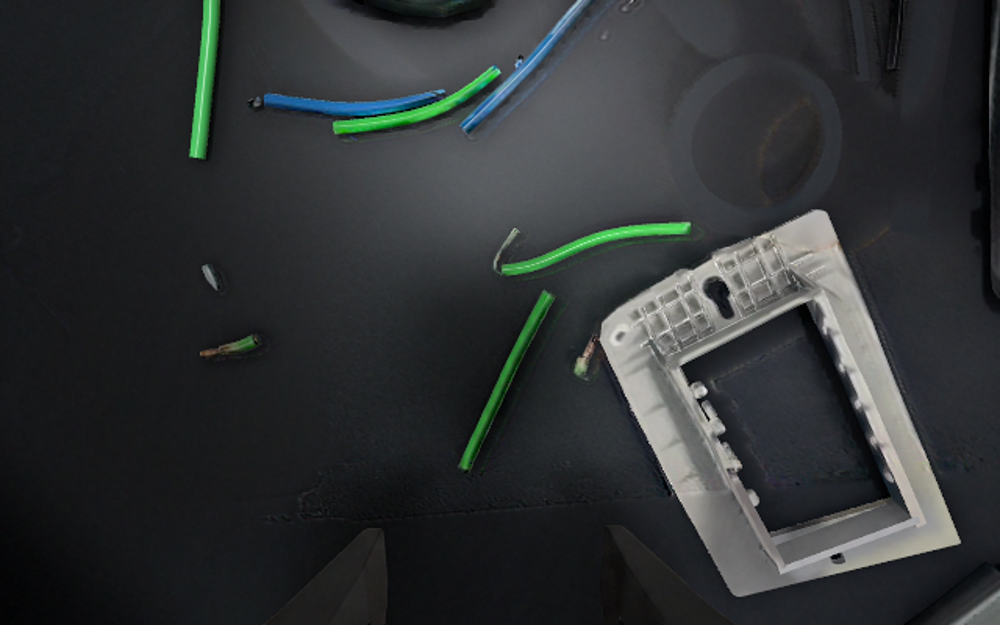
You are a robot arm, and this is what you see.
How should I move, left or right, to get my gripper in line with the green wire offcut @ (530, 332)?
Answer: right
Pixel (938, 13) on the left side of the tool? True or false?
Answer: false
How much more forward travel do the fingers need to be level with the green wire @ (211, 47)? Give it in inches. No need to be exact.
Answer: 4
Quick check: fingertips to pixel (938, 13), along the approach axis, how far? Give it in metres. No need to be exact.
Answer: 0.10
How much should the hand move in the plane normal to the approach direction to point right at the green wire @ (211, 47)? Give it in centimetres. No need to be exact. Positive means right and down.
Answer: -7, -8
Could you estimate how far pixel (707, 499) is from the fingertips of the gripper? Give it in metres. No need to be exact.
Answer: 0.10
